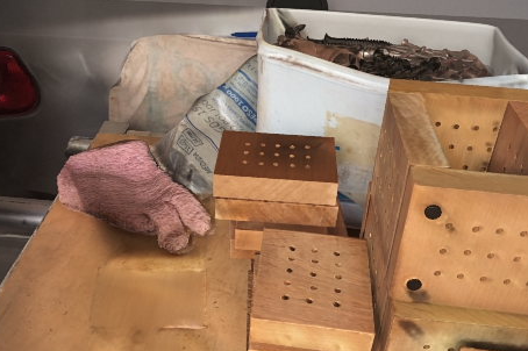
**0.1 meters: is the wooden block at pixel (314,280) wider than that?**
No

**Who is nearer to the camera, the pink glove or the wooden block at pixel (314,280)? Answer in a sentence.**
Between the pink glove and the wooden block at pixel (314,280), the one closer to the camera is the wooden block.

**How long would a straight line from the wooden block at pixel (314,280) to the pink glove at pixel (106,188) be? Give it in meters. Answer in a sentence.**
The Euclidean distance from the wooden block at pixel (314,280) to the pink glove at pixel (106,188) measures 0.304 meters.

